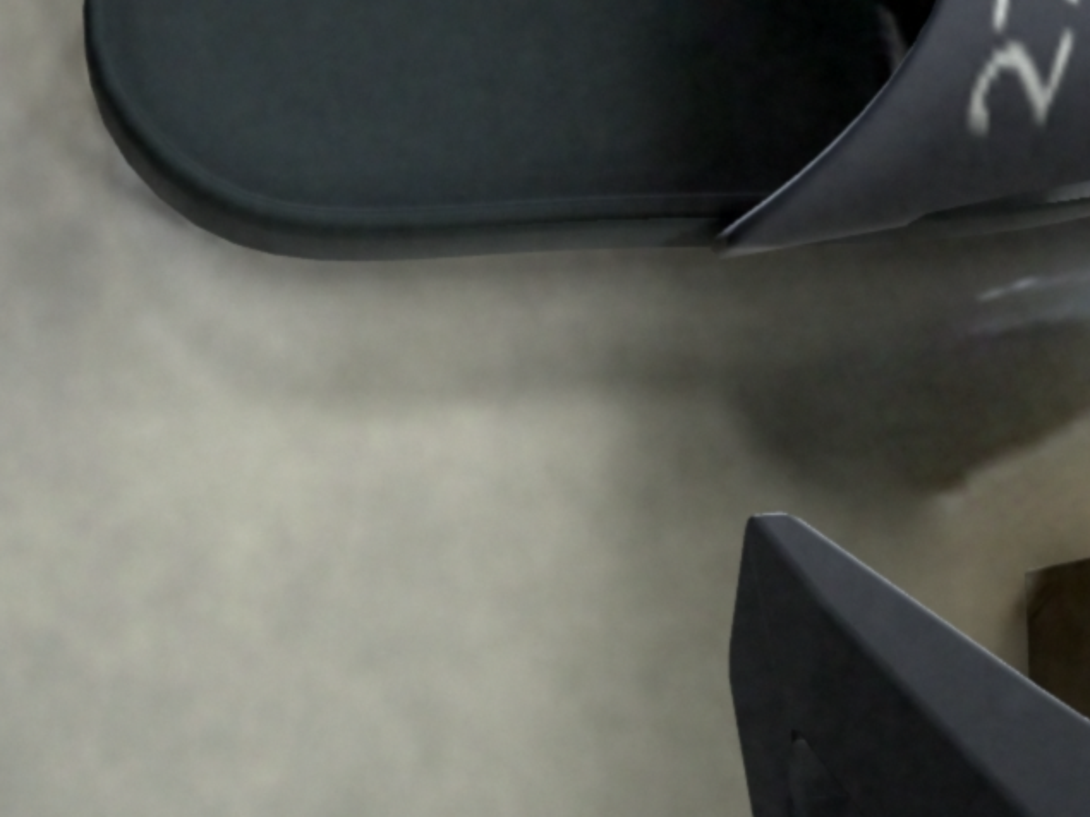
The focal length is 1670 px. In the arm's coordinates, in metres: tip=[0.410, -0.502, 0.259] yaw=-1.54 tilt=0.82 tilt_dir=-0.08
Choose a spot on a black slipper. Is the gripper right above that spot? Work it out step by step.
Black slipper: at (635, 81)
Where the gripper would land: (206, 694)
Gap right in the image ≈ 0.081 m
Gap up in the image ≈ 0.112 m
Image right, in the arm's axes = (cos(yaw), sin(yaw)) = (cos(-1.54), sin(-1.54)) = (0.031, -1.000)
Image up, in the arm's axes = (-sin(yaw), cos(yaw)) = (1.000, 0.031)
Move = gap right · image right + gap up · image up = 0.081 · (0.031, -1.000) + 0.112 · (1.000, 0.031) = (0.115, -0.078) m
Target = tip + move = (0.410, -0.502) + (0.115, -0.078) = (0.525, -0.580) m
Distance to move = √(0.115² + (-0.078)²) = 0.139 m
Lined up (within 0.02 m)? 0.139 ≥ 0.02, so no
